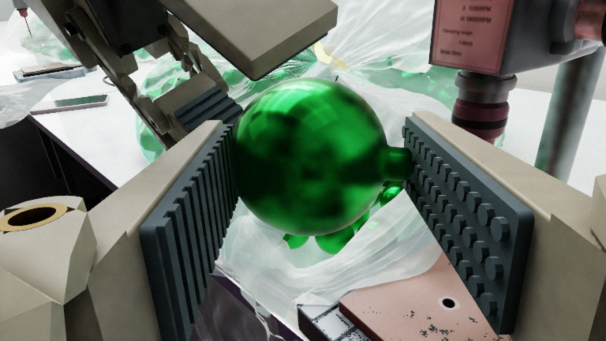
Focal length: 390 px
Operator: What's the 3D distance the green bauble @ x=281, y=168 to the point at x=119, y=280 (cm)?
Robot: about 4.0 cm
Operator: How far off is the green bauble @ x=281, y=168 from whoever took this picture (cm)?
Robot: about 7.7 cm
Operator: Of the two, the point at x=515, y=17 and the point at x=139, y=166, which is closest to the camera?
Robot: the point at x=515, y=17
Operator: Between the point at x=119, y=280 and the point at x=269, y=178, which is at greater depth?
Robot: the point at x=269, y=178
